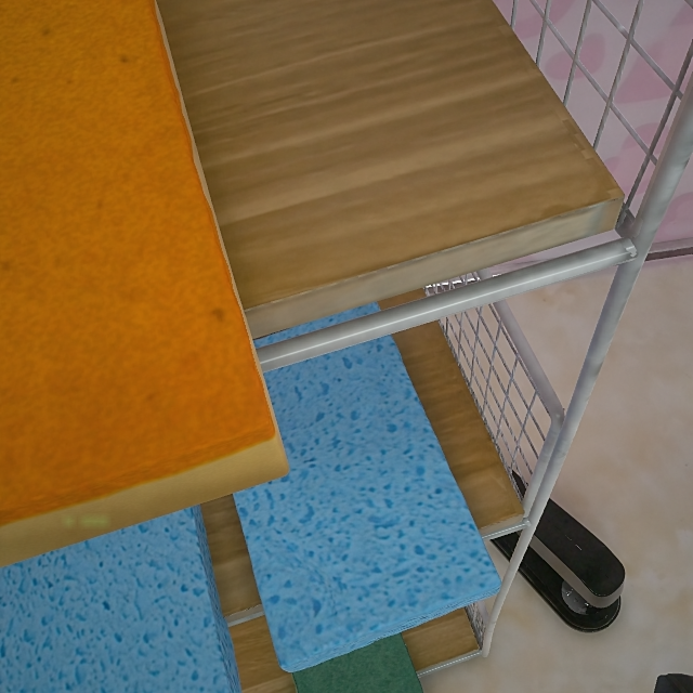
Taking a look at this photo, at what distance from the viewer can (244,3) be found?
16.8 centimetres

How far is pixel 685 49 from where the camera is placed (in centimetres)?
48.3

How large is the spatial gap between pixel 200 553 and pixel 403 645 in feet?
0.791

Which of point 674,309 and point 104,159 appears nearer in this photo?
point 104,159

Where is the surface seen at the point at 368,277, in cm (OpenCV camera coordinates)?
(0.4, -1.1, 12.8)

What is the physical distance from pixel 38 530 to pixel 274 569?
16.2 centimetres

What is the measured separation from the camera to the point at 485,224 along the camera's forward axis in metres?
0.130

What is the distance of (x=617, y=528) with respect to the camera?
20.21 inches

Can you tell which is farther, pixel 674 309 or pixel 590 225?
pixel 674 309

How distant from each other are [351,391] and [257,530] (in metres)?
0.061

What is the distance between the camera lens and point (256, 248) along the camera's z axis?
0.132 m

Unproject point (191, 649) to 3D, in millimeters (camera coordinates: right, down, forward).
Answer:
(-50, 97, 246)

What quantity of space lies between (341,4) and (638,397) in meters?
0.462

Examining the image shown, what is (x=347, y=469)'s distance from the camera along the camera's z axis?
27.1 centimetres

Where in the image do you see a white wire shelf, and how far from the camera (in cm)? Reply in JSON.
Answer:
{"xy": [442, 304], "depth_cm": 13.5}

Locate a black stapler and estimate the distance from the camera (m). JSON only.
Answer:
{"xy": [577, 576], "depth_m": 0.441}

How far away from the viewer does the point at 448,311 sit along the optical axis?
0.446 ft

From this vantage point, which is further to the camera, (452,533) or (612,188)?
(452,533)

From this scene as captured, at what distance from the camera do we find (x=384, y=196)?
13.5cm
